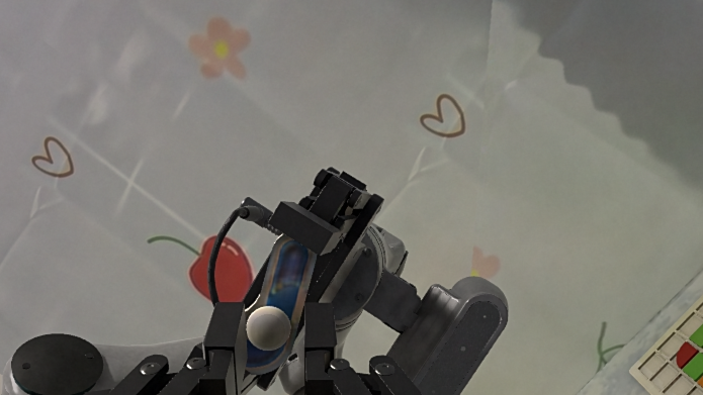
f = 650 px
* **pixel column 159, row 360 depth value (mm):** 144
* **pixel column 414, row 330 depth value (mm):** 374
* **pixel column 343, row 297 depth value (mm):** 331
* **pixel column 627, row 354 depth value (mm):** 785
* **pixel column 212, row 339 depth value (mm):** 150
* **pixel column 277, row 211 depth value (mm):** 184
